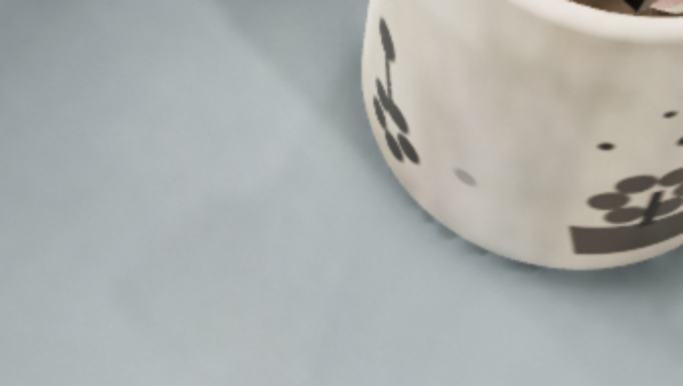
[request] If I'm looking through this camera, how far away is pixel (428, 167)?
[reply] That's 12.5 in.
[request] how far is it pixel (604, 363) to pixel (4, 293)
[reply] They're about 5.3 in apart.
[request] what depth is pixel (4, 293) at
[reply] Looks like 13.0 in.
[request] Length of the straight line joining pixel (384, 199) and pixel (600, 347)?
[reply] My estimate is 2.4 in.
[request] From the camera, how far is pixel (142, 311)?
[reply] Roughly 12.9 in from the viewpoint.
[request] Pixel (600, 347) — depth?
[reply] I'd say 12.9 in.
